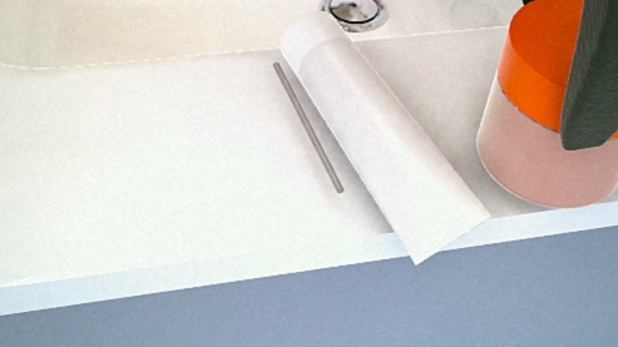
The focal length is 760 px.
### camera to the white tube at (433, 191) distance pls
0.267 metres

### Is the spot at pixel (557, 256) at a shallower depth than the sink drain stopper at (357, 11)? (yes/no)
Yes

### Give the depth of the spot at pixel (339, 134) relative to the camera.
0.290 metres

